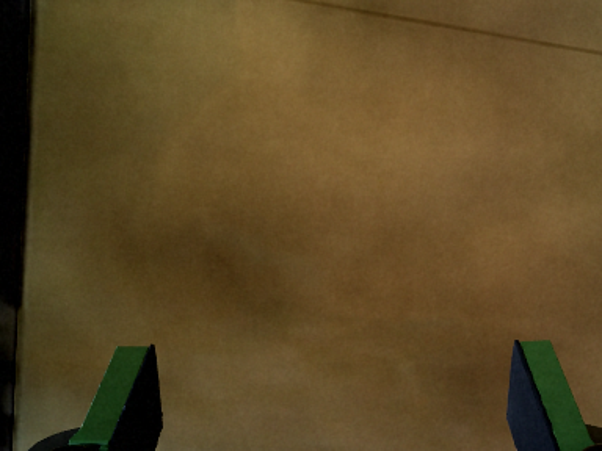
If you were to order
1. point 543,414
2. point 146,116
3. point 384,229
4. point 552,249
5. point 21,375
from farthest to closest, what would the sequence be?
point 552,249 → point 384,229 → point 21,375 → point 146,116 → point 543,414

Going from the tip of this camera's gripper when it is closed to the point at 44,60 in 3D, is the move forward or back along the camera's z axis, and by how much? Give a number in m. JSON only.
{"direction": "forward", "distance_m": 0.222}

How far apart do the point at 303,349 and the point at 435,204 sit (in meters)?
0.14

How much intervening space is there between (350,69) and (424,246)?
0.476 feet

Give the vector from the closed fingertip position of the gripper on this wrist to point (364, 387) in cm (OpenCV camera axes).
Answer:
(4.1, 9.0, 37.1)

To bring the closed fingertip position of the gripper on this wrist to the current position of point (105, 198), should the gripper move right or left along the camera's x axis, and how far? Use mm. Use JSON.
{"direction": "left", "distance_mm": 128}

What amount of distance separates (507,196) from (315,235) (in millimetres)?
150

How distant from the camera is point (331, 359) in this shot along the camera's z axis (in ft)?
1.79

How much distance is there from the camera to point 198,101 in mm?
447

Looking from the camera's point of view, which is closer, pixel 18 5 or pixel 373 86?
pixel 18 5

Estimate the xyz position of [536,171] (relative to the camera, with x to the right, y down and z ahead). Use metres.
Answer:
(0.176, -0.040, 0.540)

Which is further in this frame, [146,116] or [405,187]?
[405,187]

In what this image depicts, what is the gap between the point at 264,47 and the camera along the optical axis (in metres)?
0.45

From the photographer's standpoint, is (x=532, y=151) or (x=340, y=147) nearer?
(x=340, y=147)

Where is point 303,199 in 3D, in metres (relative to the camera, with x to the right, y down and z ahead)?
(0.002, -0.017, 0.491)

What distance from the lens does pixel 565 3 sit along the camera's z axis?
19.59 inches

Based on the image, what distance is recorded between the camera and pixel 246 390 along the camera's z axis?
532mm

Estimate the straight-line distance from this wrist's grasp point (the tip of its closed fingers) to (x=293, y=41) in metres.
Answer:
0.30

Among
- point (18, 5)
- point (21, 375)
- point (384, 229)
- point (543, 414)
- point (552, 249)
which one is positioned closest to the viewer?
point (543, 414)

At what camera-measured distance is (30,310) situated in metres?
0.46

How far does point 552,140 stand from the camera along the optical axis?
0.53 meters

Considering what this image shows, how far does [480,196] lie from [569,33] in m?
0.13

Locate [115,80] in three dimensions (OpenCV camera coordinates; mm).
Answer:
(-109, -85, 429)

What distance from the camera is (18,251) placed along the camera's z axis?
44.7 cm

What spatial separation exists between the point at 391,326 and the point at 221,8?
26.3cm

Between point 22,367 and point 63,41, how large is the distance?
0.21m

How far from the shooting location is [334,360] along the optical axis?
546 mm
